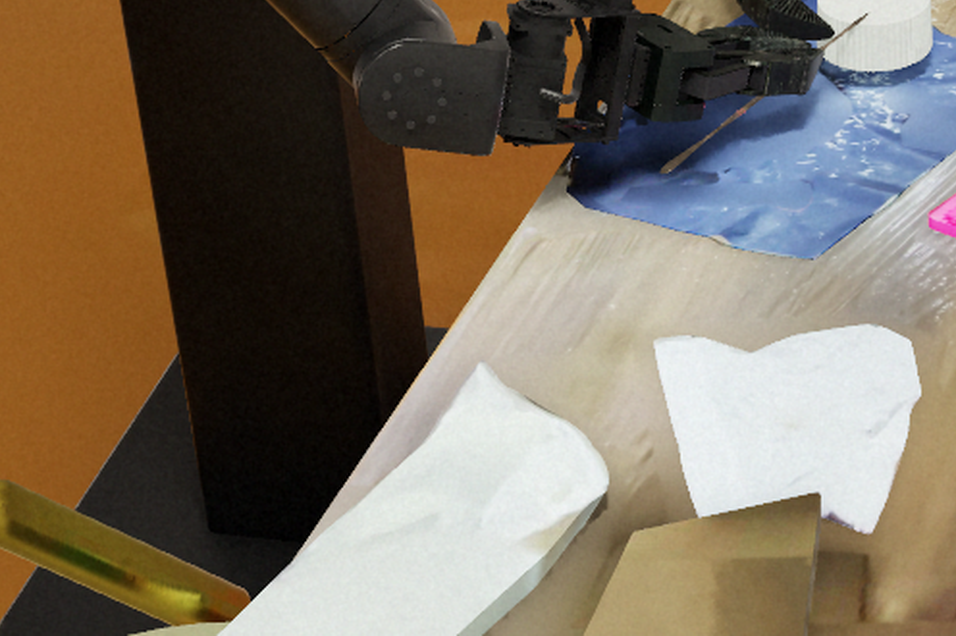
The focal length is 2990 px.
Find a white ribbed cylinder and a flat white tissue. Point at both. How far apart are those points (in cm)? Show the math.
White ribbed cylinder: pixel (893, 20), depth ≈ 225.3 cm
Flat white tissue: pixel (822, 384), depth ≈ 195.1 cm
Offset across the image ≈ 26.7 cm
Depth offset = 225.3 - 195.1 = 30.2 cm
Total distance = √(offset across the image² + depth offset²) = √(26.7² + 30.2²) = 40.3 cm
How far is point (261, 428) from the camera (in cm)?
258.8
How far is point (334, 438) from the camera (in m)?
2.571
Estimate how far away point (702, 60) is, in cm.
213.1
